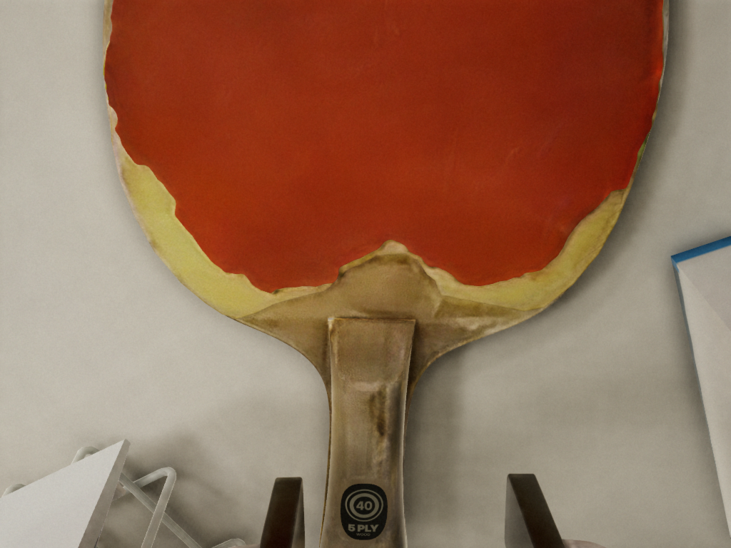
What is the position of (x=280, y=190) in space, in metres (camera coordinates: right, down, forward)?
(-0.024, -0.024, 0.206)

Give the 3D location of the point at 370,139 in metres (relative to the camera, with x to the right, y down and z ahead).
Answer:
(0.001, -0.037, 0.200)

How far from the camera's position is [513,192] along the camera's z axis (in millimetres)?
207

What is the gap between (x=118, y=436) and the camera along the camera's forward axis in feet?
0.88

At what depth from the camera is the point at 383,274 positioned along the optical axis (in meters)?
0.22

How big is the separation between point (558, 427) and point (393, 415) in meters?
0.07

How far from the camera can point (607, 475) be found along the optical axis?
0.28 metres

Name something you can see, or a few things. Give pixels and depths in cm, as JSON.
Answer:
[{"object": "white dish rack", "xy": [30, 521], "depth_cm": 21.4}]

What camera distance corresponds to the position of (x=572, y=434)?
267mm

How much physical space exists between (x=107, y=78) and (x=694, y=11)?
158mm

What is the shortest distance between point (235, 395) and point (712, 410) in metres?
0.16

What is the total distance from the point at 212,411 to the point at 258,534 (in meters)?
0.07

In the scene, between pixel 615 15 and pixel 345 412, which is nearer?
pixel 615 15

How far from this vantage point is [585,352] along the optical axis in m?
0.25

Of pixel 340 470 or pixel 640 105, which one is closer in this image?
pixel 640 105

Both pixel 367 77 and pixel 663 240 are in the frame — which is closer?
pixel 367 77

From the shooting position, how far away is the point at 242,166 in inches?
7.99

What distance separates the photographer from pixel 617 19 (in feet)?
0.61
